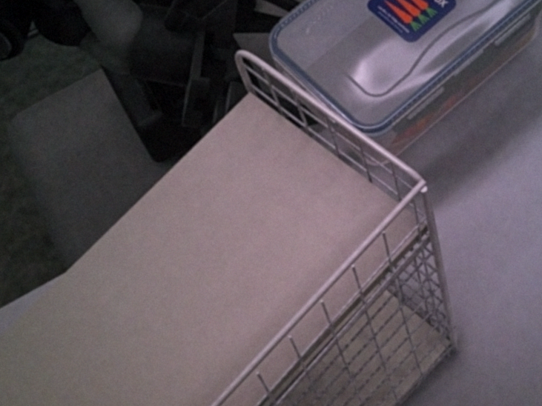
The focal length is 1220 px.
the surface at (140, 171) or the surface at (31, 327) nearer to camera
surface at (31, 327)
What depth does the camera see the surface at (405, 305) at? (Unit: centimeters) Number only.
88.2
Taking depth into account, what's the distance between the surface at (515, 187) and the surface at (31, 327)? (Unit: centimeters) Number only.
39.2
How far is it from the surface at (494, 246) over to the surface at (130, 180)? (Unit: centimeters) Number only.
69.4
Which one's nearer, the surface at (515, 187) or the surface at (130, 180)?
surface at (515, 187)
